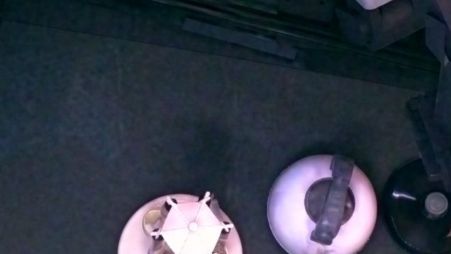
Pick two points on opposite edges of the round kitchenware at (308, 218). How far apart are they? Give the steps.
Actual size: about 12.4 cm
Edges: (276, 240), (368, 179)
Apparent size = sqrt((368 - 276)^2 + (240 - 179)^2) = 110 px
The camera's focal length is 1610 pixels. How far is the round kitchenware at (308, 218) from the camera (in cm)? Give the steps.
Distance = focal length * actual size / apparent size = 1610 * 12.4 / 110 = 181.5 cm
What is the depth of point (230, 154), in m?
1.84
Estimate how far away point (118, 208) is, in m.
1.81
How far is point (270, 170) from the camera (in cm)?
184.1
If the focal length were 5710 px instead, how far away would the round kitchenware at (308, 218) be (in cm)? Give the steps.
Distance = focal length * actual size / apparent size = 5710 * 12.4 / 110 = 643.7 cm
